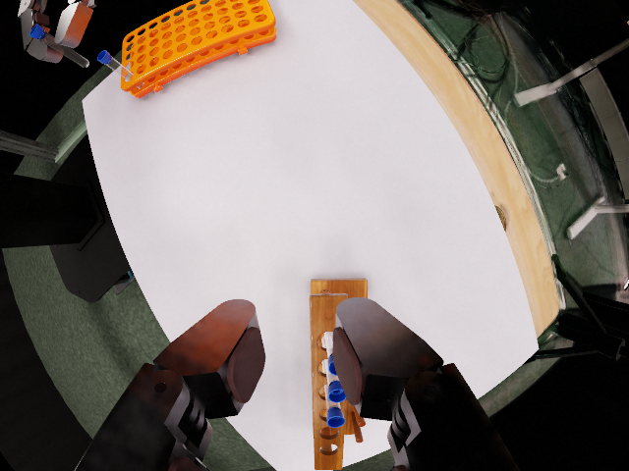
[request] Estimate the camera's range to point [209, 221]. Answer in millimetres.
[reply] 309 millimetres
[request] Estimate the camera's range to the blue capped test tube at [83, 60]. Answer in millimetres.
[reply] 193 millimetres
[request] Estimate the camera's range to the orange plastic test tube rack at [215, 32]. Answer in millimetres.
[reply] 288 millimetres
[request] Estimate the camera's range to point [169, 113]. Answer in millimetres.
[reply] 306 millimetres
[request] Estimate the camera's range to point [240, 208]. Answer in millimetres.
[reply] 309 millimetres
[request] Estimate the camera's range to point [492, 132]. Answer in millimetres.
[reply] 325 millimetres
